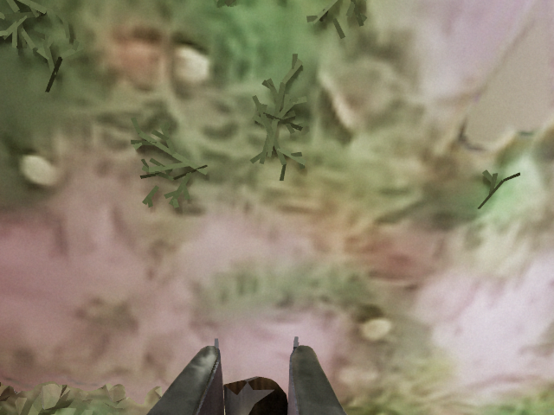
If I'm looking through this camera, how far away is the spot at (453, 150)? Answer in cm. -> 21.8 cm
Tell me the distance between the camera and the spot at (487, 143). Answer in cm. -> 21.7 cm
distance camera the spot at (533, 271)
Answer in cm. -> 24.5 cm
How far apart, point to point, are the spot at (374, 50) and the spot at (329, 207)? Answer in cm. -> 6.5 cm
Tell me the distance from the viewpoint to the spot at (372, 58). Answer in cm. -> 20.2 cm
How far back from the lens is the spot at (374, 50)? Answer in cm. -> 20.1 cm
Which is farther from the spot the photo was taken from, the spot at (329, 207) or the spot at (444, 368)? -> The spot at (444, 368)
